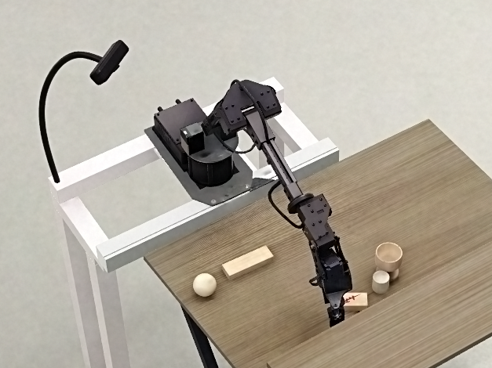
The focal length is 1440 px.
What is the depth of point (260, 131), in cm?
239.9
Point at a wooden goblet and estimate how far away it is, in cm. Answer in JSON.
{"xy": [383, 260], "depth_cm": 255.6}
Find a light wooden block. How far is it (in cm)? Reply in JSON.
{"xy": [240, 266], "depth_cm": 258.4}
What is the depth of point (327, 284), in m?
2.395
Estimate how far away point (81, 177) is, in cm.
276.8
